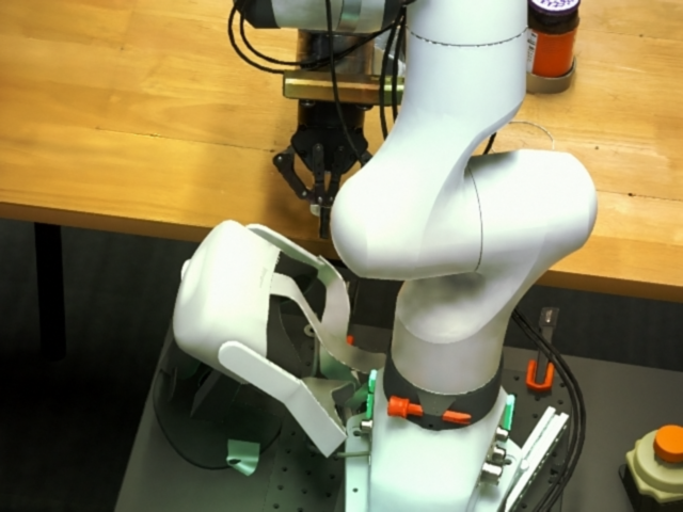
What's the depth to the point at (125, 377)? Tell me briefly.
Roughly 362 centimetres from the viewpoint.
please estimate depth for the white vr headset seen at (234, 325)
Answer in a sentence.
The camera is 227 centimetres from the white vr headset seen at (234, 325).
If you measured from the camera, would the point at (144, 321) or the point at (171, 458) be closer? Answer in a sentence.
That's the point at (171, 458).
